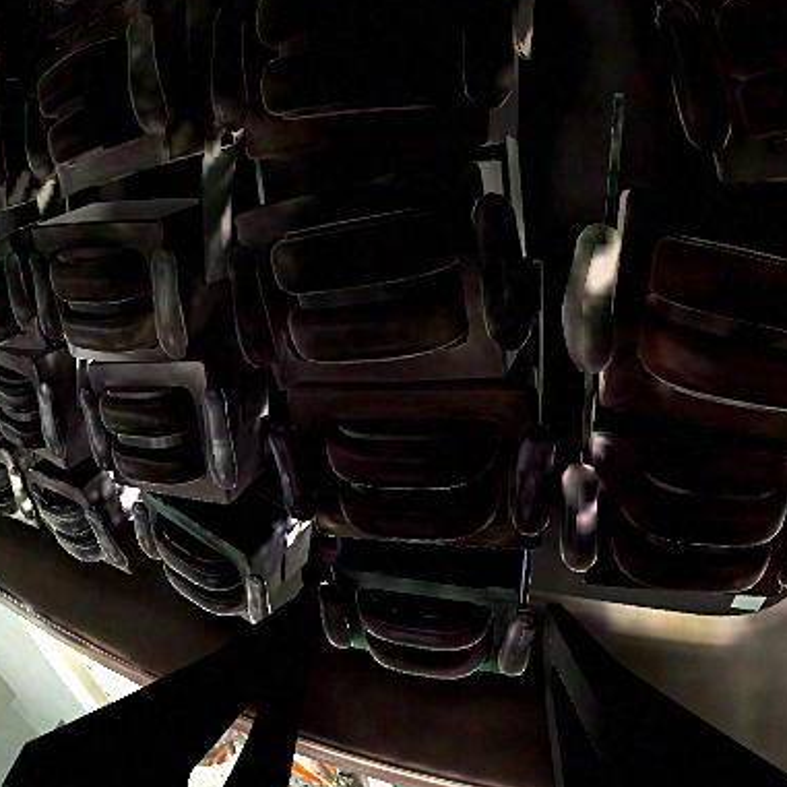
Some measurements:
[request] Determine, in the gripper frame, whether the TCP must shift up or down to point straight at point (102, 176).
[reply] up
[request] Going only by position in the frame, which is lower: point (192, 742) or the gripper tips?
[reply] point (192, 742)
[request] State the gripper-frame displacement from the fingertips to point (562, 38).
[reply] 28 mm right, 125 mm up and 11 mm forward
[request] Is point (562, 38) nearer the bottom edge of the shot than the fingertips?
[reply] no
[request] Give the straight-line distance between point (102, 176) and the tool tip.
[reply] roughly 126 mm
